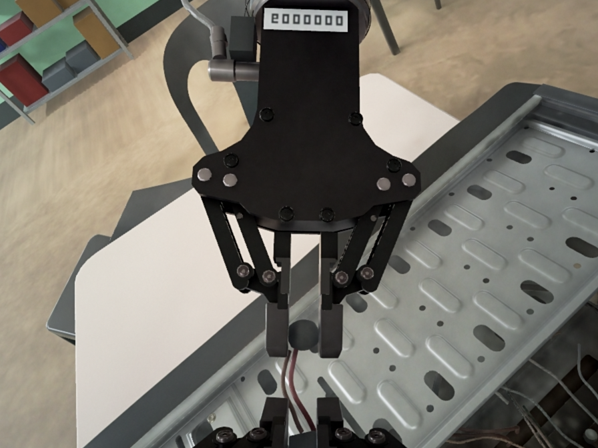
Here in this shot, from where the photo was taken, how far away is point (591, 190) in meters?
0.254

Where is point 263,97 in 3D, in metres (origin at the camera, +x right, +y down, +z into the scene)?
(-0.015, -0.052, 0.180)

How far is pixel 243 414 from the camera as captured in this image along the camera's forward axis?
0.259m

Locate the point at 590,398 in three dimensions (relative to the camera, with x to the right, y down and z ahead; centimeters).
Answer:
(21.4, 12.8, 31.4)

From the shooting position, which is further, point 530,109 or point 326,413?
point 530,109

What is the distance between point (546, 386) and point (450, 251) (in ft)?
0.527

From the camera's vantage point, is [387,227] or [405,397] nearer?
[387,227]

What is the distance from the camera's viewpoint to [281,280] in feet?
0.544

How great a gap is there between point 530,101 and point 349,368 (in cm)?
22.1

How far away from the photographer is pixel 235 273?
0.546 feet

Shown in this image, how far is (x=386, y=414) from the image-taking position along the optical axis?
0.226m

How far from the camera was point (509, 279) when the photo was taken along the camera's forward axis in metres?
0.243

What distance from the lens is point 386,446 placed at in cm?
12.5

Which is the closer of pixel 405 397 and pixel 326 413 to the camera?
pixel 326 413

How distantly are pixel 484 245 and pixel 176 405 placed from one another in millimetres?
212

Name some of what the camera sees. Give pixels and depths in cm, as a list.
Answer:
- small dark speaker (302,335): 16.7 cm
- dark plastic chair (180,57): 110.0 cm

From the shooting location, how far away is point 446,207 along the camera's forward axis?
29.0cm

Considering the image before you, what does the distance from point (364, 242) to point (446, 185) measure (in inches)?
6.07
